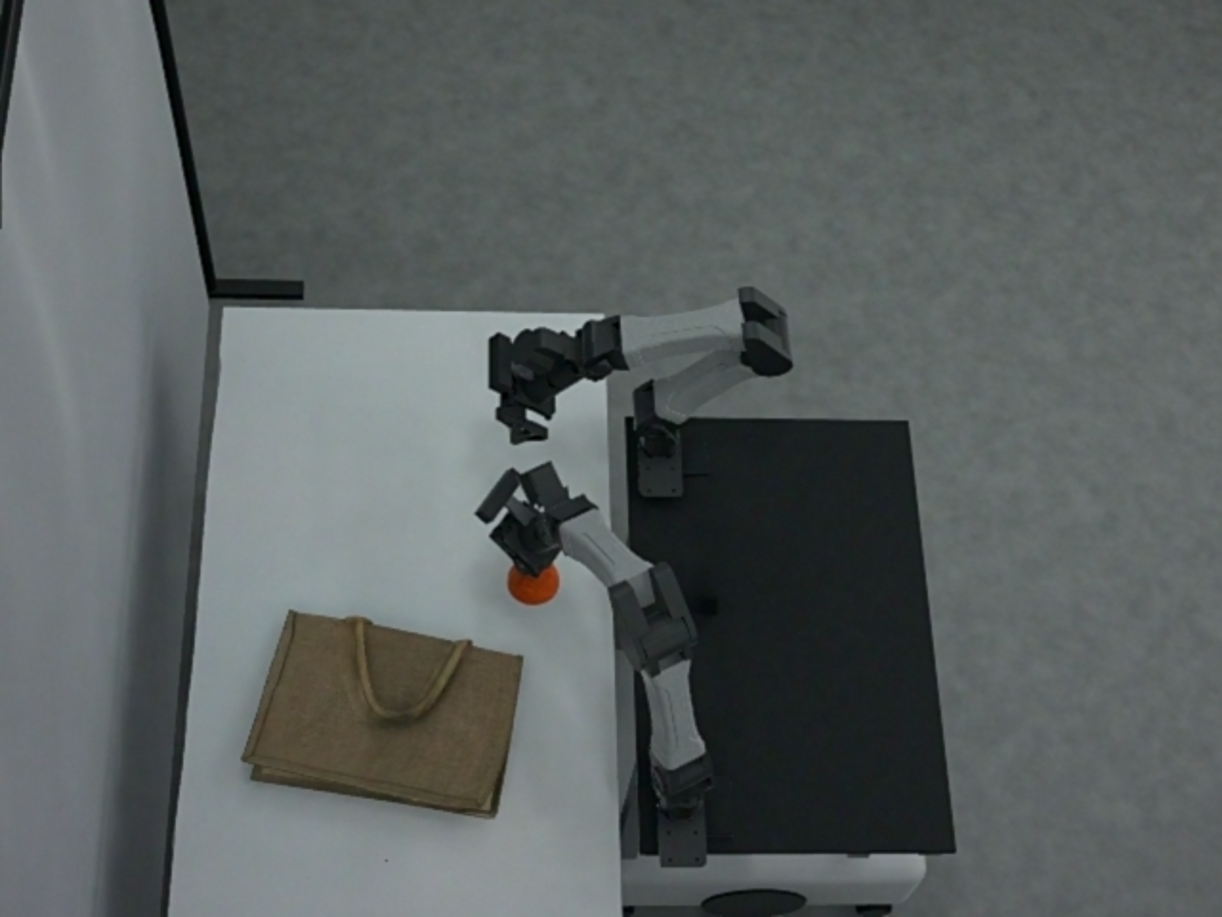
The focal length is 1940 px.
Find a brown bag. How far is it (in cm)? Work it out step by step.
Location: (390, 742)
Edges: (263, 691), (511, 731)
Apparent span = sqrt((511 - 263)**2 + (731 - 691)**2) = 251 px
Actual span ~ 38.5 cm
Distance from the camera = focal length * actual span / apparent span = 1940 * 38.5 / 251 = 297.6 cm
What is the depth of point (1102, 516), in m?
4.156
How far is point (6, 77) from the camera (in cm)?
224.5
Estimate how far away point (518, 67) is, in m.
4.591
